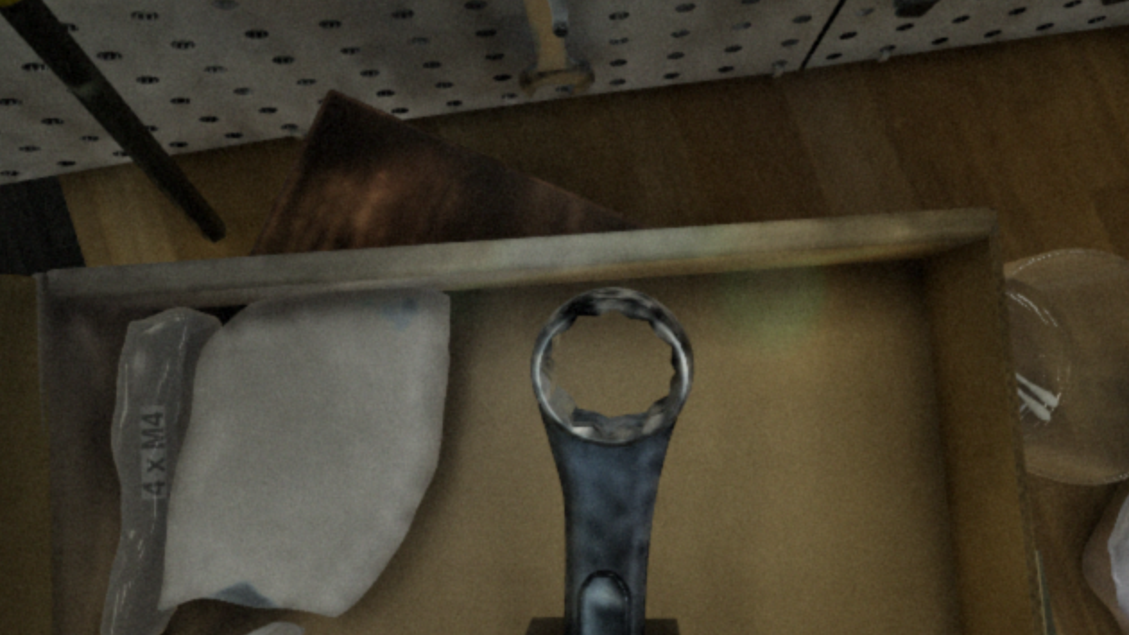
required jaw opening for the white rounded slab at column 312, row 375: 0.07 metres.
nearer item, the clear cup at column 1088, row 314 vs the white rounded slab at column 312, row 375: The white rounded slab.
